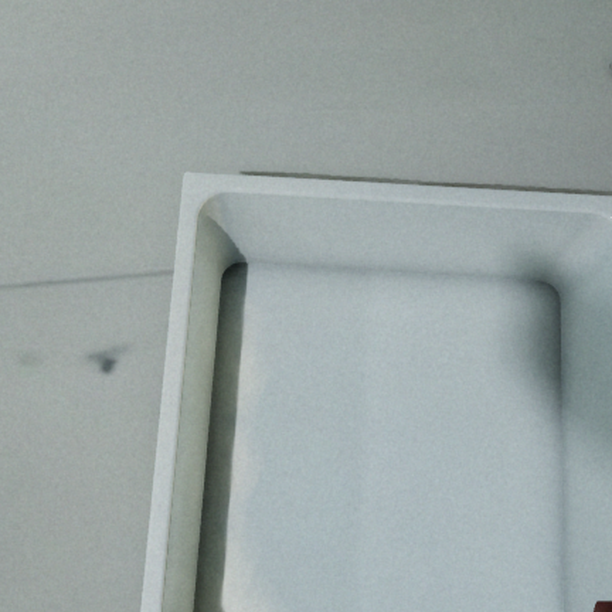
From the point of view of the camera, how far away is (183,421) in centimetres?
53.0

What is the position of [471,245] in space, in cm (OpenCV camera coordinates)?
(9.8, -3.6, 60.8)

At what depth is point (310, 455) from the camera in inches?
23.60

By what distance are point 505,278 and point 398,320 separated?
73 mm

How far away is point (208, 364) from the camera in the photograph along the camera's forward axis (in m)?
0.598

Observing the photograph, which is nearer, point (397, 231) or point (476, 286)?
point (397, 231)

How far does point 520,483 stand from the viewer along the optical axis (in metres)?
0.600

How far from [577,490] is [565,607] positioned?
6.7cm

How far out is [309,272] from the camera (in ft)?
2.093

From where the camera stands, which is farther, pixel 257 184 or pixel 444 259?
pixel 444 259

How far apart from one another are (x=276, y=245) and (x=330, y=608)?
22.0cm

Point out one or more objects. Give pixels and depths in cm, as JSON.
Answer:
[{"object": "white plastic tray", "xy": [325, 407], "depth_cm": 61.0}]

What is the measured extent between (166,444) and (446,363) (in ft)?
0.643

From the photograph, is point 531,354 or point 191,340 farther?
point 531,354

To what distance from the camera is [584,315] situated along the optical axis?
0.602 metres

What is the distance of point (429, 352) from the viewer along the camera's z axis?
0.624 m

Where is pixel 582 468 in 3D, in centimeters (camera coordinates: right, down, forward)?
(15.8, 9.3, 57.7)

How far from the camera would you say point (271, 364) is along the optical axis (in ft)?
2.024
